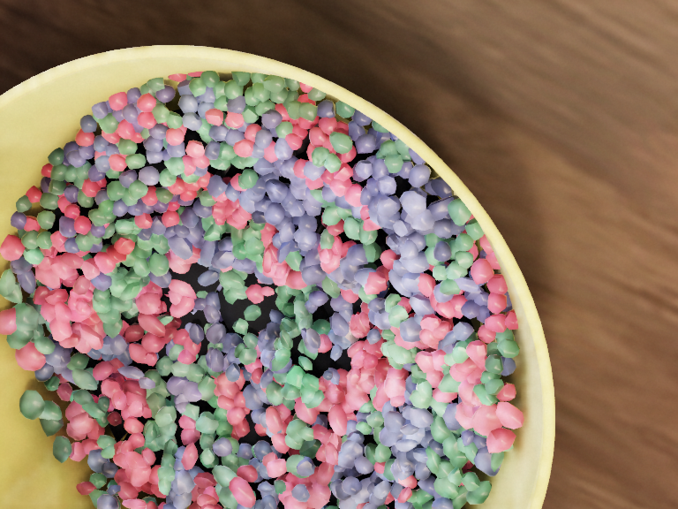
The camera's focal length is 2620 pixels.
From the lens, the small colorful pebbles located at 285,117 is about 65.1 centimeters away.
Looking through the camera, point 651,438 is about 69.3 centimeters away.
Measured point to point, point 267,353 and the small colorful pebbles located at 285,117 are 7.1 centimeters apart.
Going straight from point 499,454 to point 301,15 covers 12.4 centimeters.
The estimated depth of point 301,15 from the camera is 67.6 centimeters.
